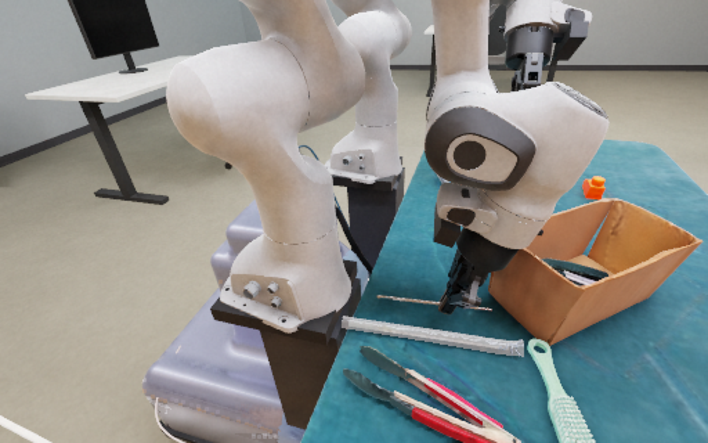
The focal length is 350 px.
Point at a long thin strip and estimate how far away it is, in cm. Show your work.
Pixel: (349, 324)
Edge pixels: (341, 324), (524, 348)
Size in pixels = √((524 - 341)² + (348 - 324)²) = 185 px
Physical size ≈ 27.0 cm
Distance = focal length × physical size / size in pixels = 350 × 27.0 / 185 = 51.1 cm
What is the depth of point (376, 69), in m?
0.783
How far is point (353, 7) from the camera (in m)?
0.810
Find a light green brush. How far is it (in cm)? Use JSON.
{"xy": [574, 434], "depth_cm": 39.8}
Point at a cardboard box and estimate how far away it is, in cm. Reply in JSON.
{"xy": [549, 309], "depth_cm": 48.6}
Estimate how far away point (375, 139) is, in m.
0.899
